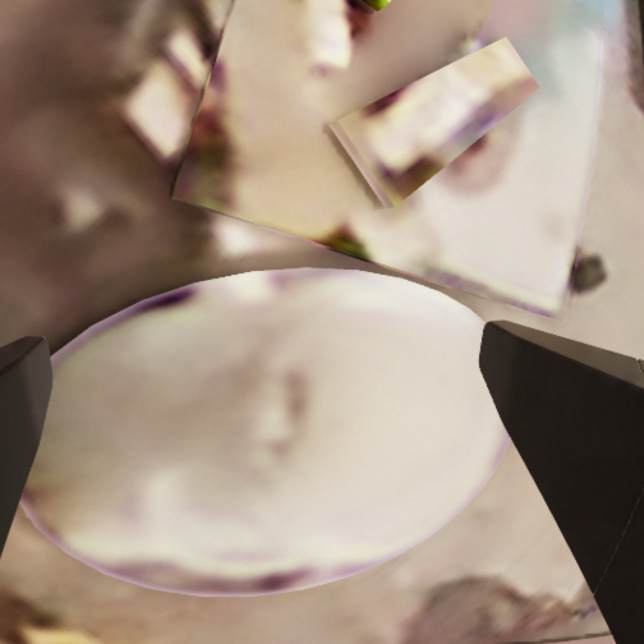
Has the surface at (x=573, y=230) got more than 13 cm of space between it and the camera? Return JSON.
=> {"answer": true}
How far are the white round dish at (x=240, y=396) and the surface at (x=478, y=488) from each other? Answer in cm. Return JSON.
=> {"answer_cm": 13.9}
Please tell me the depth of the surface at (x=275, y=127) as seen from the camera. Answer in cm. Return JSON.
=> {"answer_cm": 23.7}
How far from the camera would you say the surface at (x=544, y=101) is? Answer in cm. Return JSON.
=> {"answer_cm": 30.7}
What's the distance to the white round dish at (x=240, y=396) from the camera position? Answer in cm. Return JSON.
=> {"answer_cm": 24.5}
